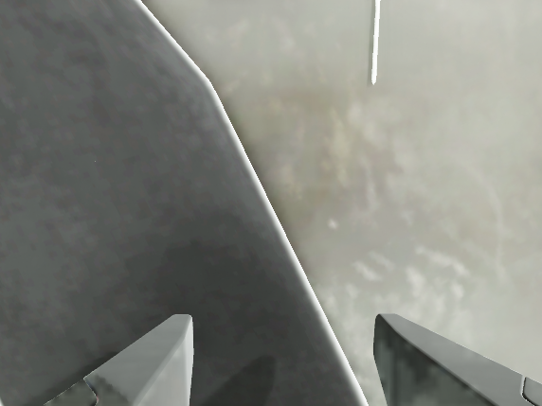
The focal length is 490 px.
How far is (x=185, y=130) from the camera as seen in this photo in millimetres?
119

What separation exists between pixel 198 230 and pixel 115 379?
5.8 cm

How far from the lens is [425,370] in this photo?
0.270ft

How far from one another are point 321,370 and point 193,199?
0.202 feet

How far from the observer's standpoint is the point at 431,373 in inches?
3.17

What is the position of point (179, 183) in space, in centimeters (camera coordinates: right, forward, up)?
(-2.3, 12.2, 0.5)

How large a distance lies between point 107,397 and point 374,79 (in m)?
0.096

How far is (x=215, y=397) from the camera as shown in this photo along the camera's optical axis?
0.137 metres

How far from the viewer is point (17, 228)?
0.119 meters

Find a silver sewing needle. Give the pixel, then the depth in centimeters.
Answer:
(376, 26), 12.2 centimeters

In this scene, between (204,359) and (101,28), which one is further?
(204,359)

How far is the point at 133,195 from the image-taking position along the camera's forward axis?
12.0 centimetres

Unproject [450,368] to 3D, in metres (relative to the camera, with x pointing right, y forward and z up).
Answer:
(0.027, 0.077, -0.025)

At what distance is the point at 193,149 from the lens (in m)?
0.120

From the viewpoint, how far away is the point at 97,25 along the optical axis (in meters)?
0.110

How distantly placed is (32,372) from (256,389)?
2.47 inches
